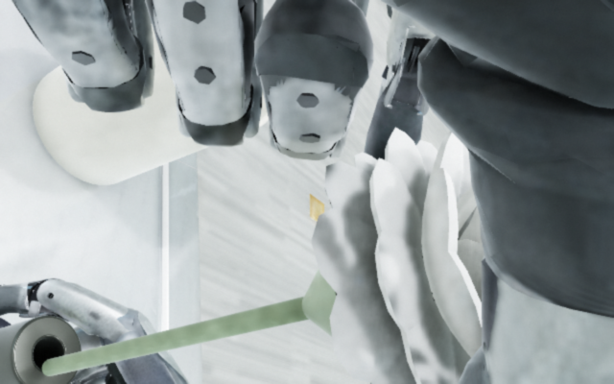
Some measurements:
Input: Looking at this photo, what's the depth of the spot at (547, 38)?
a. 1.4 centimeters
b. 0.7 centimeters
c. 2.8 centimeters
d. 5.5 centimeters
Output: c. 2.8 centimeters
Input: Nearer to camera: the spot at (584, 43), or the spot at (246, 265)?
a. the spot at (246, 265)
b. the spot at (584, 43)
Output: b. the spot at (584, 43)
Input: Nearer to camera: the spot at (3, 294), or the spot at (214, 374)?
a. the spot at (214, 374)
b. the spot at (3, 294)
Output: b. the spot at (3, 294)
